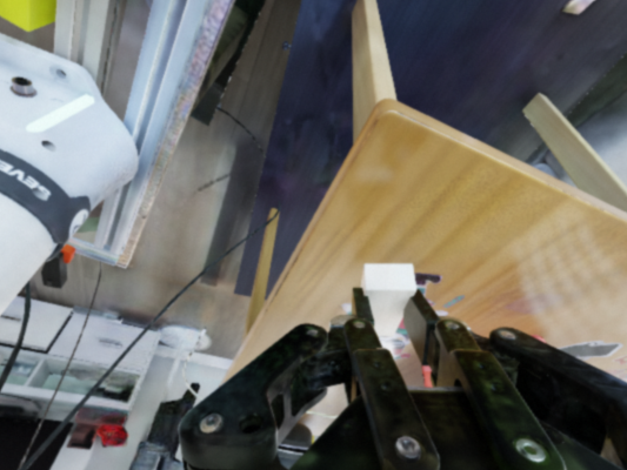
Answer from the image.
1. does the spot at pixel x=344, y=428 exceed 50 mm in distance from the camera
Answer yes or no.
Yes
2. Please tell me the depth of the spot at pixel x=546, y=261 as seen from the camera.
Around 202 mm
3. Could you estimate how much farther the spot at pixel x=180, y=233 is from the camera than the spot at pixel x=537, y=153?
Around 677 mm
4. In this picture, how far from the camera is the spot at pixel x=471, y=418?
Around 77 mm
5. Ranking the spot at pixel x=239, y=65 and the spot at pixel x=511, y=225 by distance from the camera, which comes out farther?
The spot at pixel x=239, y=65
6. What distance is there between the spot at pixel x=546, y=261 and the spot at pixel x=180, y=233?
Around 1588 mm
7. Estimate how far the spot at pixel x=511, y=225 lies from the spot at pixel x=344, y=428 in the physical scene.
Around 162 mm
